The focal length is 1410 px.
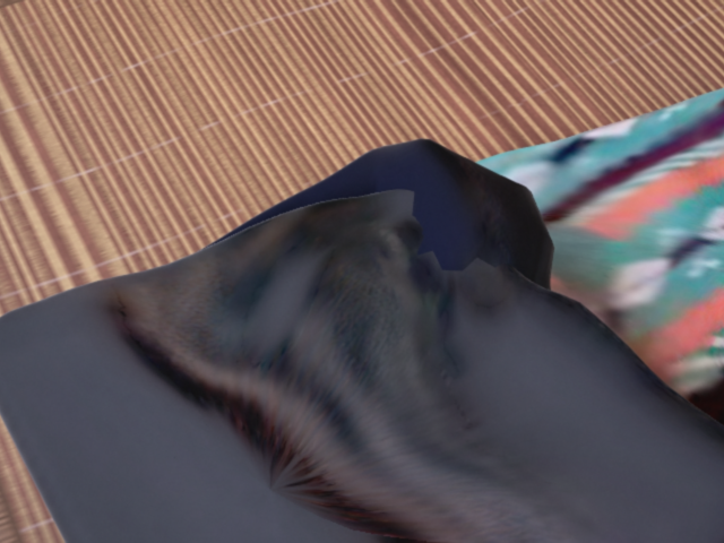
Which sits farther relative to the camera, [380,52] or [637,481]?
[380,52]

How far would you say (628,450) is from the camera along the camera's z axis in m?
0.63

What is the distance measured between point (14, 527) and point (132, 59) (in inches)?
15.43

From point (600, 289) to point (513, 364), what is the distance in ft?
0.54

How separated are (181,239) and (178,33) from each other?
20.6 cm

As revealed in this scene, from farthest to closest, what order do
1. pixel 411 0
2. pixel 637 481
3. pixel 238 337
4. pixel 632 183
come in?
pixel 411 0, pixel 632 183, pixel 238 337, pixel 637 481

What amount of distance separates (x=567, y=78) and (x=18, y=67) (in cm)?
40.3

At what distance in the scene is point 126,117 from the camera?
100.7cm

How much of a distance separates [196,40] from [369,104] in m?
0.15

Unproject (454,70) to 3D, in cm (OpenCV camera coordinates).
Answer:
(6.7, -14.7, 103.0)

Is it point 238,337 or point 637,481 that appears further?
point 238,337

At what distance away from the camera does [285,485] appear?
59.6cm

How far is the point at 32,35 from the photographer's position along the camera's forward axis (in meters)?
1.07

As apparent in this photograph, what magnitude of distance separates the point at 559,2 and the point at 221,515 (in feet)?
1.98

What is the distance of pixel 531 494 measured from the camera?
0.61 meters

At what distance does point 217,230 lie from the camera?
0.94 metres

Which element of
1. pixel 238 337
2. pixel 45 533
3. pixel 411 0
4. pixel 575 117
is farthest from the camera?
pixel 411 0

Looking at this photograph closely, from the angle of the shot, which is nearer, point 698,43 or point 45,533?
point 45,533

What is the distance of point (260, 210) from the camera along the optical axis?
3.100 feet

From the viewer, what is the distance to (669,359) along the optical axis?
2.555 feet

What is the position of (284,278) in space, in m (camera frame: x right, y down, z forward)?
(-0.039, 0.004, 0.710)

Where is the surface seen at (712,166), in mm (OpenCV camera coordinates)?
(216, -65, 869)

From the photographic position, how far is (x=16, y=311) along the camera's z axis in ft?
2.27
